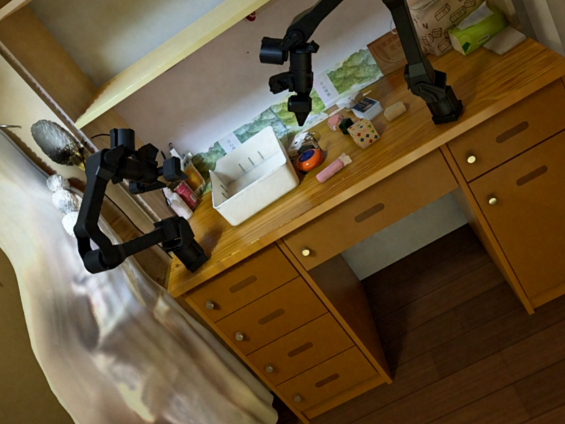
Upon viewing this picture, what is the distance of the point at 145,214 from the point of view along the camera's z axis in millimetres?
1769

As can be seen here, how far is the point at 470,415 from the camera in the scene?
166.7 cm

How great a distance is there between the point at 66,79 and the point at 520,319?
5.219 ft

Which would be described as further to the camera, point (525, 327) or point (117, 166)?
point (525, 327)

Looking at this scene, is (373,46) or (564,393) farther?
(373,46)

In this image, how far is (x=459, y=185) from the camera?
5.105 feet

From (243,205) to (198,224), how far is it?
0.257 meters

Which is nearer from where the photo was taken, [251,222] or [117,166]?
[117,166]

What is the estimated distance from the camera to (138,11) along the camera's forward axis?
1782 millimetres

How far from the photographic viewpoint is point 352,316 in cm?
188.0

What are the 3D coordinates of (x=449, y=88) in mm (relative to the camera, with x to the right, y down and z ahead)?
(417, -308, 1414)

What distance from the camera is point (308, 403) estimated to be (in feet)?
6.311

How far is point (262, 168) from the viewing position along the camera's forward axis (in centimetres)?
188.1

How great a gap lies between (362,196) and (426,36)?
60.1 cm

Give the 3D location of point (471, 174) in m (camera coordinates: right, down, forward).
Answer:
(0.506, -0.099, 1.520)

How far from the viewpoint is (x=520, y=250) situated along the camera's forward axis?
1.661 metres

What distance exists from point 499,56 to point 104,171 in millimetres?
1093
